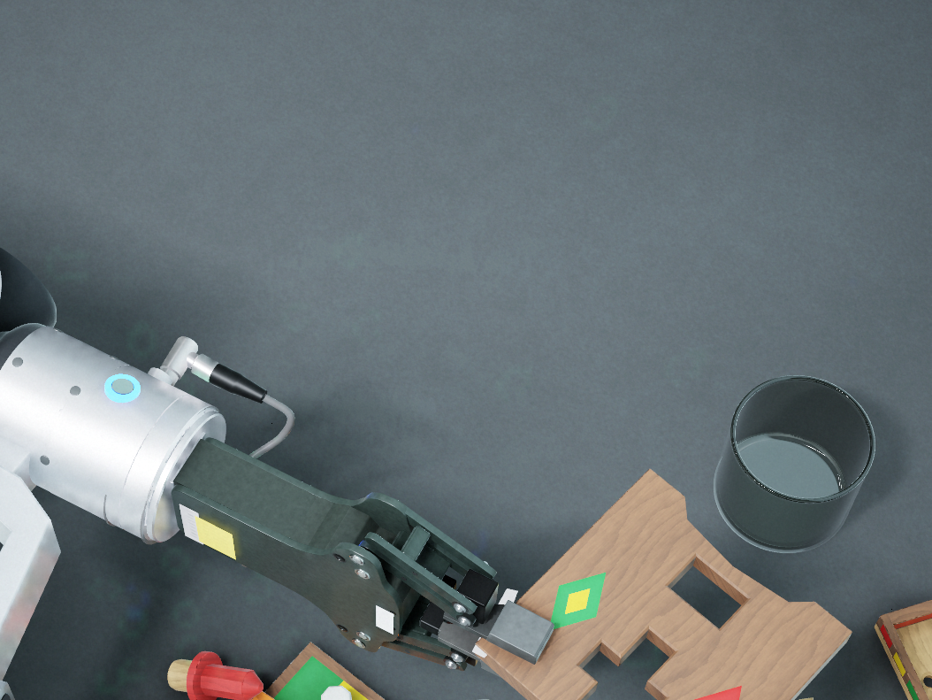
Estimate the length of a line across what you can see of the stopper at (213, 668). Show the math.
Physical size ≈ 2.0 cm
Endpoints: (212, 652), (217, 697)
Size in pixels = sqrt((217 - 212)^2 + (697 - 652)^2) = 45 px
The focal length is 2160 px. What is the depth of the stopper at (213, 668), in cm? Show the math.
Depth = focal length * physical size / size in pixels = 2160 * 2.0 / 45 = 96.0 cm
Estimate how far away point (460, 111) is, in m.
1.115
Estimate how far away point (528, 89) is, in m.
1.121
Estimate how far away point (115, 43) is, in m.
1.133
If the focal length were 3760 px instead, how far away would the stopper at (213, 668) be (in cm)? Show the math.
Depth = focal length * physical size / size in pixels = 3760 * 2.0 / 45 = 167.1 cm
